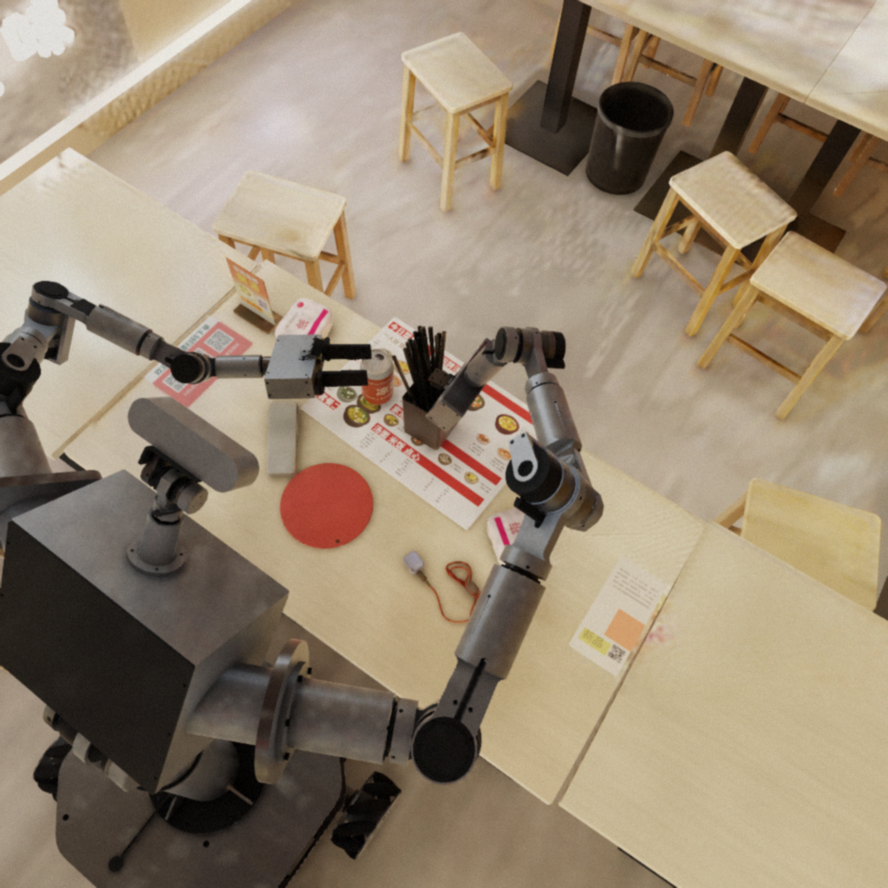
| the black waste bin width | 0.24 m |
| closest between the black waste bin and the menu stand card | The menu stand card |
